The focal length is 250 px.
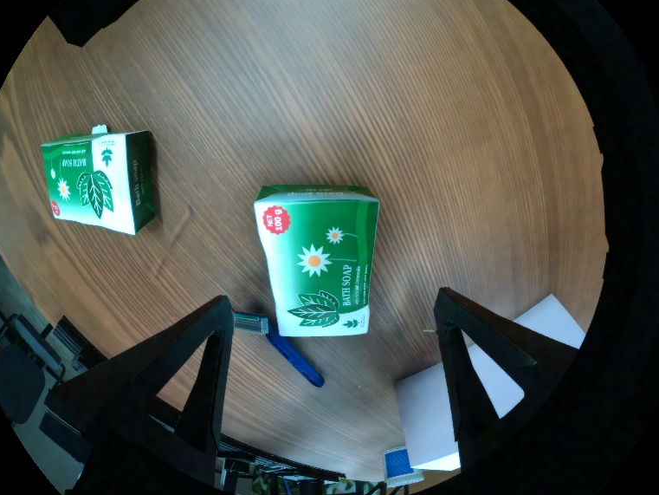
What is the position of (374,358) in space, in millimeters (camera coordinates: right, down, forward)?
(39, 96, 201)

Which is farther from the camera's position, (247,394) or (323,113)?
(247,394)

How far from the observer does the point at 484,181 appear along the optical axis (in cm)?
12.5

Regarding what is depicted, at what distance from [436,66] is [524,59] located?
0.064 m

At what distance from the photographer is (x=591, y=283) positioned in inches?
7.12

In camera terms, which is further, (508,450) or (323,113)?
(323,113)

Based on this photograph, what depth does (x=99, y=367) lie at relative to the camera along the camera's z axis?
0.128ft

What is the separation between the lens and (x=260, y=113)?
106 mm

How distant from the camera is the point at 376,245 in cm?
14.5

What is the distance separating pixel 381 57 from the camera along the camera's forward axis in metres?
0.093

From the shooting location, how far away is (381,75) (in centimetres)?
9.8

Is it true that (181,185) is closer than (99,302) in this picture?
Yes

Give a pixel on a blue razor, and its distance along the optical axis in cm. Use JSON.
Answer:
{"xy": [283, 342], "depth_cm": 17.4}

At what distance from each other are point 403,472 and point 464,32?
23.47 inches

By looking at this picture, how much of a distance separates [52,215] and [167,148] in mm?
154

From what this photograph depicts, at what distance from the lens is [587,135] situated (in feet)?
0.337

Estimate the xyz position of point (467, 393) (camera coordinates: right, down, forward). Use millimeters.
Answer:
(51, 54, 73)

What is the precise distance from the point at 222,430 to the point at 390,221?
421mm
